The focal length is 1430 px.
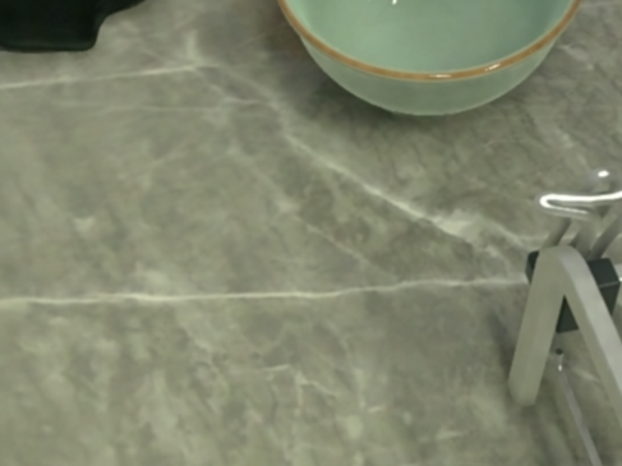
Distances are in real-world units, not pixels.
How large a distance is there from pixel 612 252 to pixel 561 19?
89 mm

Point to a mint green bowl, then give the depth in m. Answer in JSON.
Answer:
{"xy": [423, 7], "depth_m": 0.601}

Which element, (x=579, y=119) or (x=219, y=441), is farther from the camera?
(x=579, y=119)

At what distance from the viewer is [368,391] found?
509 mm

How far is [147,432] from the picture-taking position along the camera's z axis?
501 mm

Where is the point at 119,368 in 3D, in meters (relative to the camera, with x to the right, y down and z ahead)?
(-0.070, 0.049, 0.516)

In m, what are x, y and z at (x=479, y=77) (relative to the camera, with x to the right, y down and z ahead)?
(0.060, -0.056, 0.516)

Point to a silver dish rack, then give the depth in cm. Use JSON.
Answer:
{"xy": [552, 270], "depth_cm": 43.3}

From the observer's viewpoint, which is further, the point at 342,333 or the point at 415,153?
the point at 415,153

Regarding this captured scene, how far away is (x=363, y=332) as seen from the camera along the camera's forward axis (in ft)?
1.718

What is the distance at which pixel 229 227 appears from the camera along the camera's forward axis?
55.3 cm

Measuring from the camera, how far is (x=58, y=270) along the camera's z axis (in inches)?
21.36

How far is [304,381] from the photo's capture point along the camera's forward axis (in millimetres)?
512

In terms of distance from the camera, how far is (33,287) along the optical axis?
1.764 ft

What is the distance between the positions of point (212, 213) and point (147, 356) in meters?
0.068

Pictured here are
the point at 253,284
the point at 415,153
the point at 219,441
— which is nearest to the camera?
the point at 219,441

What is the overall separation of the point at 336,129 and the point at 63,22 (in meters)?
0.132

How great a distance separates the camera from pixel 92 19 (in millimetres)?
618

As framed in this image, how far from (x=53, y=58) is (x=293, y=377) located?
0.191m
